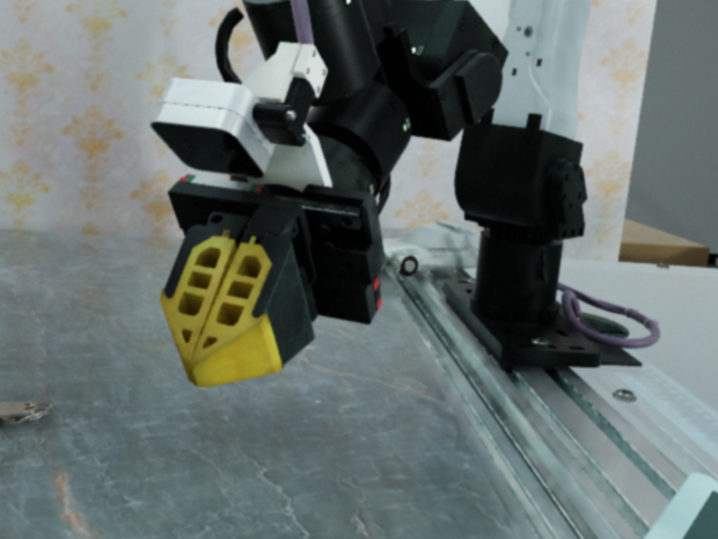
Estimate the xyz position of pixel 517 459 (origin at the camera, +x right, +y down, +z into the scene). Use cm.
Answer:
(8.7, 10.4, 48.6)

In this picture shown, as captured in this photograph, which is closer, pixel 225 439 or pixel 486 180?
pixel 225 439

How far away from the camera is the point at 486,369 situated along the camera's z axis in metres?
0.578

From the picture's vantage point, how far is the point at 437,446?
1.451ft

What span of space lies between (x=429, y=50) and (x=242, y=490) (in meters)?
0.265

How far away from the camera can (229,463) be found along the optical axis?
1.325 feet

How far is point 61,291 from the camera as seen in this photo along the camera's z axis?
0.663 m

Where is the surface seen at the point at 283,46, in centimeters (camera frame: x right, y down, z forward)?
(-3.2, -9.5, 37.6)

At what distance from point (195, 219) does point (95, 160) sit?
55.0 centimetres

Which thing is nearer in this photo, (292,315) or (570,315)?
(292,315)

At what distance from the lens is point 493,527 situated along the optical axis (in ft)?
1.200

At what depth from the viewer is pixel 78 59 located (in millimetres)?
911

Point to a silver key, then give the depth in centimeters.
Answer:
(2, 412), 42.6 centimeters

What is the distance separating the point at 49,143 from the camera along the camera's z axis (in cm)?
92.5

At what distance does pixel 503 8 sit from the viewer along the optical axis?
1.744 feet

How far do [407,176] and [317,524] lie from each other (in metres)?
0.655

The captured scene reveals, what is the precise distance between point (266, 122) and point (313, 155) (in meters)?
0.041

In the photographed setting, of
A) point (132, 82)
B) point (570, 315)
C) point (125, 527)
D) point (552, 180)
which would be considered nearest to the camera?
point (125, 527)
